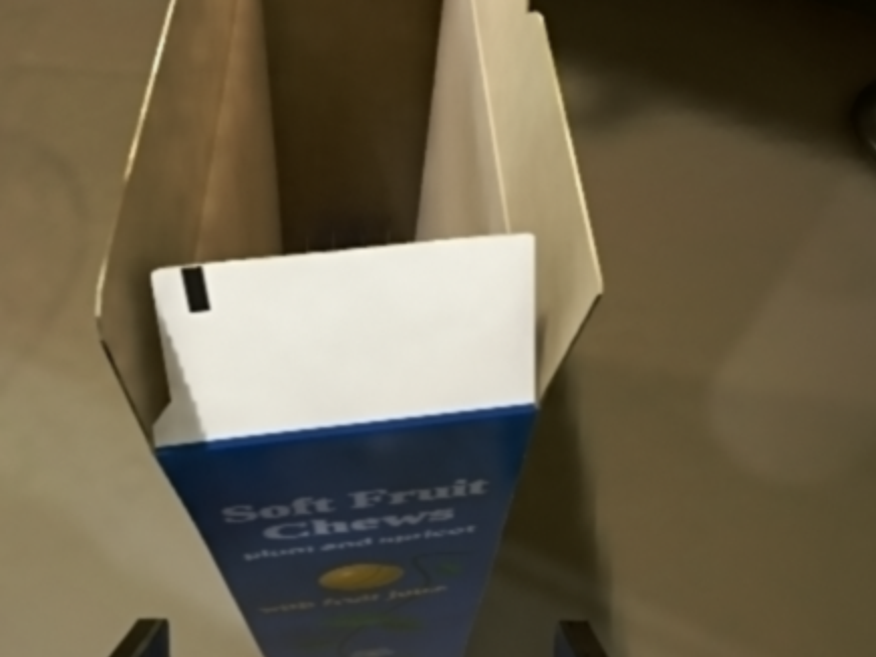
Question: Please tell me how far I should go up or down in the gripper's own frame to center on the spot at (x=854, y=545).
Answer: down by 2.5 cm

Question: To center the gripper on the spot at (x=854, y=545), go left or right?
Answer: right

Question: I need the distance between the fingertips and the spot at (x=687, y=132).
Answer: 38.4 cm

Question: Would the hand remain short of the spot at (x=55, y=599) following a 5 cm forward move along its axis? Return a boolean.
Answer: true

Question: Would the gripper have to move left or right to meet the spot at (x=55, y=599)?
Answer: left

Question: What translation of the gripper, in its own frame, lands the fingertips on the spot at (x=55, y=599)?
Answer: left by 12.2 cm, down by 3.6 cm and forward by 11.4 cm

